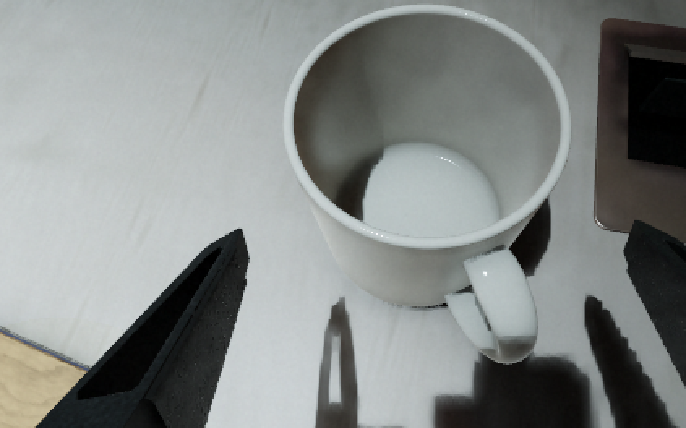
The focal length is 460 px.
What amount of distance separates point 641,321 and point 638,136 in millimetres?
158

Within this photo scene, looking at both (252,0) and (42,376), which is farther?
(252,0)

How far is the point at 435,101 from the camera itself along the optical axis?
201 mm

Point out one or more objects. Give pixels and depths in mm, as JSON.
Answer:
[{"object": "white mug", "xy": [441, 213], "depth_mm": 222}]

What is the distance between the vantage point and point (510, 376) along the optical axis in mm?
195

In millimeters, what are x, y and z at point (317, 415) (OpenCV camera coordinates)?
(-10, 86, 198)

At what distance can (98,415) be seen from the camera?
7.5 cm

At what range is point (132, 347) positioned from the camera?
92mm

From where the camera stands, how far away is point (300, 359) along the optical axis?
0.209 meters

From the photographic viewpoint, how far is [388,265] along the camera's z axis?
14.8cm

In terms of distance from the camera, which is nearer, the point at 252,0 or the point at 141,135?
the point at 141,135

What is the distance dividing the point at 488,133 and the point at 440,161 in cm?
3.9

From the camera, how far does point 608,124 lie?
23.5 centimetres

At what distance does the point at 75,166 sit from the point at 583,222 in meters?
0.265

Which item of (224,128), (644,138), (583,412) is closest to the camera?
(583,412)

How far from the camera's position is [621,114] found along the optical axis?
0.236 m

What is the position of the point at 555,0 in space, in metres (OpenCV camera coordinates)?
(0.131, -0.131, 0.274)

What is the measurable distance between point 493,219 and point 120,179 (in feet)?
0.634
